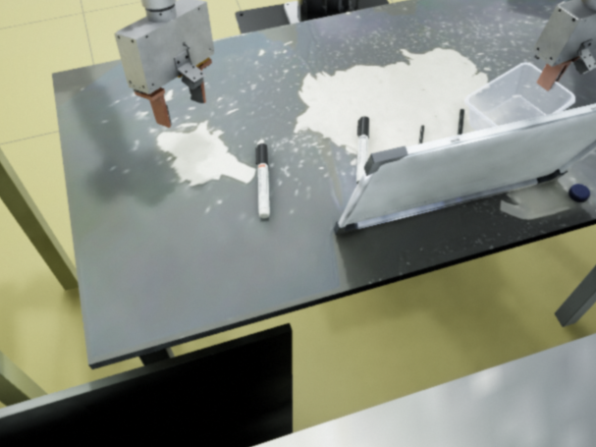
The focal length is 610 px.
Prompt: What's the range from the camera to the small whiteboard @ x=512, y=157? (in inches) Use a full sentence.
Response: The depth at the small whiteboard @ x=512, y=157 is 34.3 in.

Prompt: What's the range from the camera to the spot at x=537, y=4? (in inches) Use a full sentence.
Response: The depth of the spot at x=537, y=4 is 51.3 in.

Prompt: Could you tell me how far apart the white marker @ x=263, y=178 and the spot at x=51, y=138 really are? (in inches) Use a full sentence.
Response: The estimated distance from the spot at x=51, y=138 to the white marker @ x=263, y=178 is 52.1 in.

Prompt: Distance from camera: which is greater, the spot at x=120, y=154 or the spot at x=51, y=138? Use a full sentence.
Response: Between the spot at x=120, y=154 and the spot at x=51, y=138, the more distant from the lens is the spot at x=51, y=138.

